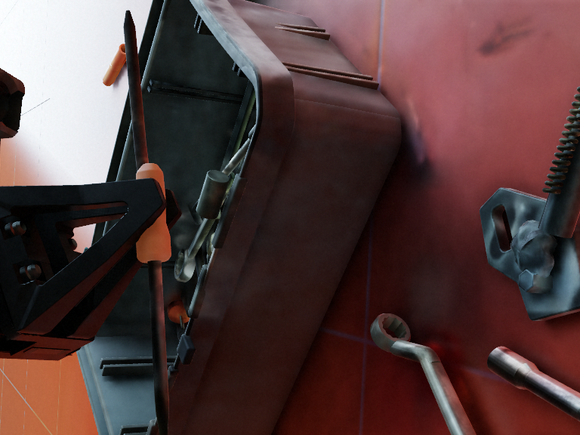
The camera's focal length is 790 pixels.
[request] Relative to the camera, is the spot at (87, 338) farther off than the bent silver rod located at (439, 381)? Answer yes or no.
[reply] no
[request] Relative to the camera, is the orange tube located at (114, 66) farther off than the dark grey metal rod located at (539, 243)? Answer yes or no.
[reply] yes
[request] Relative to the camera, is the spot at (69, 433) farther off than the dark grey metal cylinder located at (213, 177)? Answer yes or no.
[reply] yes
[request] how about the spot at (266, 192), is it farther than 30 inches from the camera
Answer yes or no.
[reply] no
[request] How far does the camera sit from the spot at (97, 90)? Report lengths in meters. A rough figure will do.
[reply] 1.23 meters
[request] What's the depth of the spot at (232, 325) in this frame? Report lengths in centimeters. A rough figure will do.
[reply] 55 centimeters
